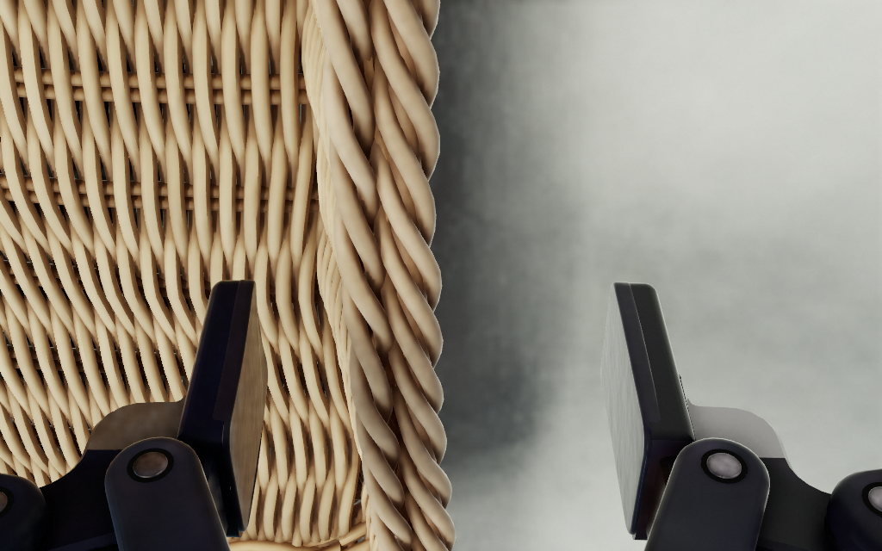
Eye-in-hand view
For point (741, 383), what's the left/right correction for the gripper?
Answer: Right by 0.072 m.
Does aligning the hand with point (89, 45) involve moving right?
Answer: No.
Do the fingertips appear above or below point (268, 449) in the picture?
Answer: Above.
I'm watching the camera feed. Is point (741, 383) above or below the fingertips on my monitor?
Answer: Below.
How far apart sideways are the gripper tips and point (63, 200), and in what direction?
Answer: Left by 0.077 m.
